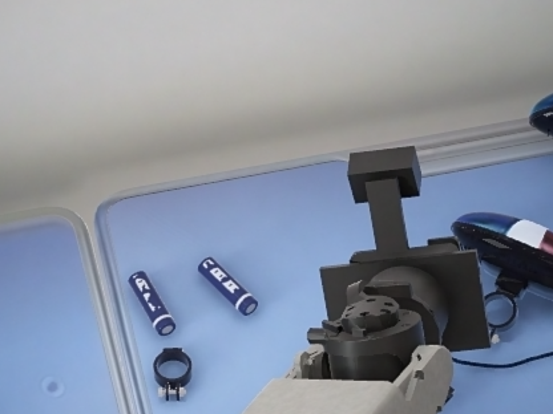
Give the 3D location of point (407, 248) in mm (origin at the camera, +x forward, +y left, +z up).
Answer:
(2094, -83, -27)

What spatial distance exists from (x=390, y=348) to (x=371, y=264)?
15.0cm

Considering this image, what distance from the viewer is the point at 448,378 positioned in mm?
1987

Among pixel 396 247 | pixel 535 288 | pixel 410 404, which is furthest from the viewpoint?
pixel 535 288

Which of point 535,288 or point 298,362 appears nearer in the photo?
point 298,362

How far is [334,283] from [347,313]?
5.01 inches

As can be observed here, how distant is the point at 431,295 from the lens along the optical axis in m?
2.08

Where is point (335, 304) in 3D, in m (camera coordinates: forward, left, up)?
(2.128, -0.038, -0.063)

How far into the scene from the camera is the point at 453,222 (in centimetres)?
226.1

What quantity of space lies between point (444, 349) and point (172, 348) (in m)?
0.30

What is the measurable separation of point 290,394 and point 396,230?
17.8 cm

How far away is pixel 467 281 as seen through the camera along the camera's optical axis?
210.8 centimetres

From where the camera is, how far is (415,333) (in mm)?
1985

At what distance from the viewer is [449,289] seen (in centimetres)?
211.2

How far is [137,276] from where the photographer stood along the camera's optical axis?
2.26 meters

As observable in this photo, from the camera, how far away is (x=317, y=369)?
201.2 cm
